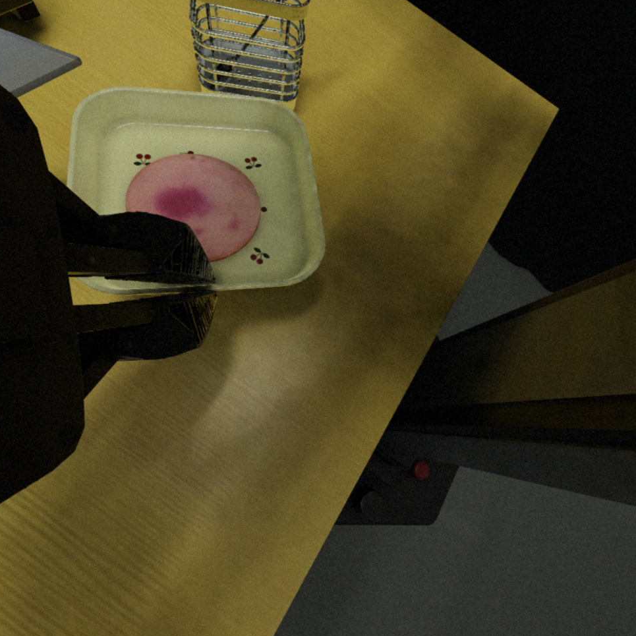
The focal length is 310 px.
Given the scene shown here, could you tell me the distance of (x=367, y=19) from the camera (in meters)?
0.437

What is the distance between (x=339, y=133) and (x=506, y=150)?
0.757 feet

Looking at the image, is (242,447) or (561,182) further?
(561,182)

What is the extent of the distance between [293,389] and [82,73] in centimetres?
37.9

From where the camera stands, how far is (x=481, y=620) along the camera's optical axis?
84.8 centimetres

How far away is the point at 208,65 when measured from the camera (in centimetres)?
33.6

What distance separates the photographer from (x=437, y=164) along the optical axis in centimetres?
37.6

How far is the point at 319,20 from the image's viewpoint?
415mm

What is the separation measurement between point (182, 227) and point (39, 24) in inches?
15.12

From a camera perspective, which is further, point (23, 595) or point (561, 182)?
point (561, 182)

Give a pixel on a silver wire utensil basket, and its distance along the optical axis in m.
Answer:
[271, 74], 0.350 m

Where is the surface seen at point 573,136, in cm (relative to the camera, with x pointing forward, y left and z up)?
(86.4, -71.4, 50.7)

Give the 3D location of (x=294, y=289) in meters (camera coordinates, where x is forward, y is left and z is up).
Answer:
(0.287, 0.022, 0.026)

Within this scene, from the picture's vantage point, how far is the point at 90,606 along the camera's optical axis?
0.628ft

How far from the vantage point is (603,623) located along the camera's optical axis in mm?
909

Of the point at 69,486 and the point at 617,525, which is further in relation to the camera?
the point at 617,525

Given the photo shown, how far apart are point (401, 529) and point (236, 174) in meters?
1.019

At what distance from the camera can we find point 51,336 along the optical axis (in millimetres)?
67
